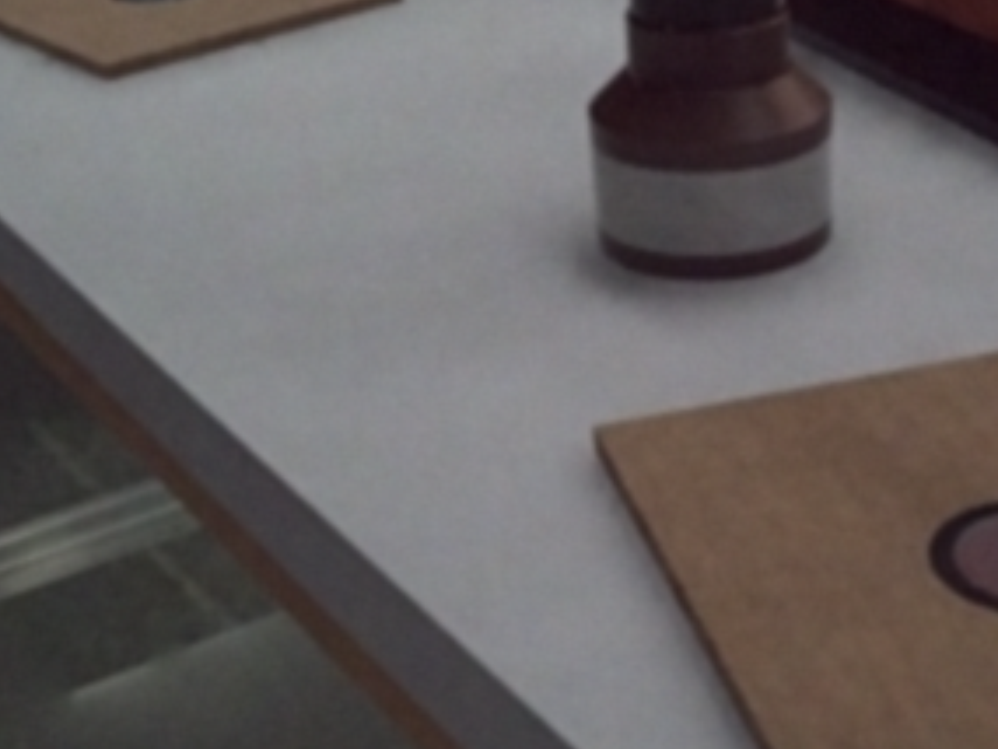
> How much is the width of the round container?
approx. 51 mm
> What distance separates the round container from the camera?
approx. 360 mm
